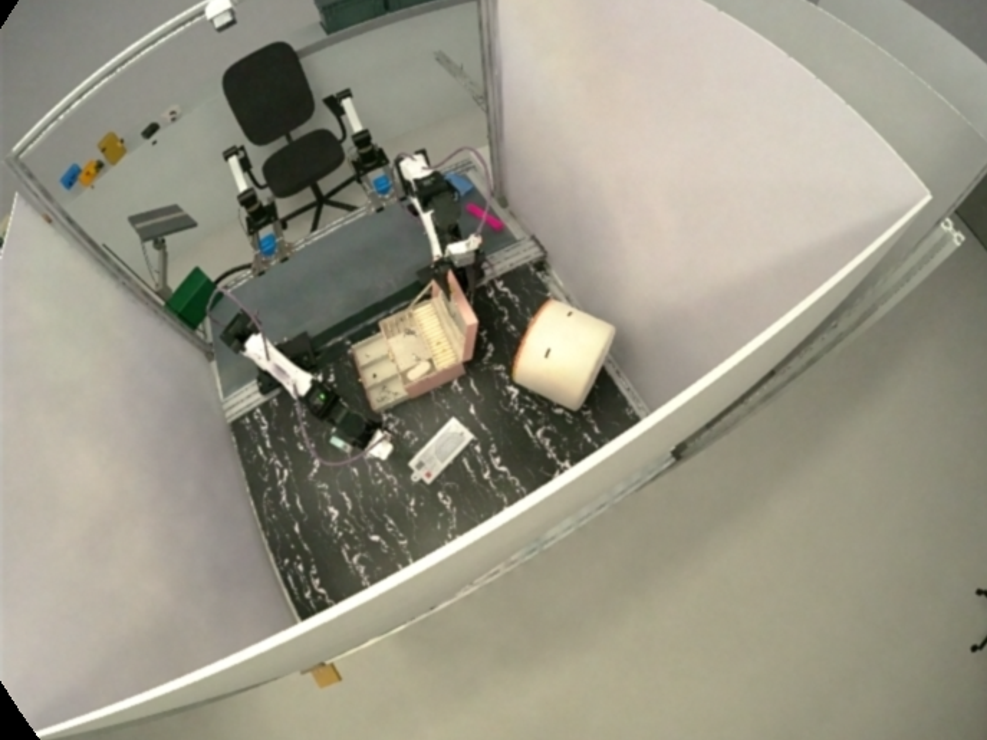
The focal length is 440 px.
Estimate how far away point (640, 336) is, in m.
1.100
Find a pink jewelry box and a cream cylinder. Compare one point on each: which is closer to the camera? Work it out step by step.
Pink jewelry box: pixel (456, 342), depth ≈ 117.7 cm
Cream cylinder: pixel (553, 338), depth ≈ 100.5 cm
Comparison: 100.5 < 117.7
Closer to the camera: cream cylinder
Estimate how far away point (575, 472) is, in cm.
20.6
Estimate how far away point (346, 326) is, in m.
1.279
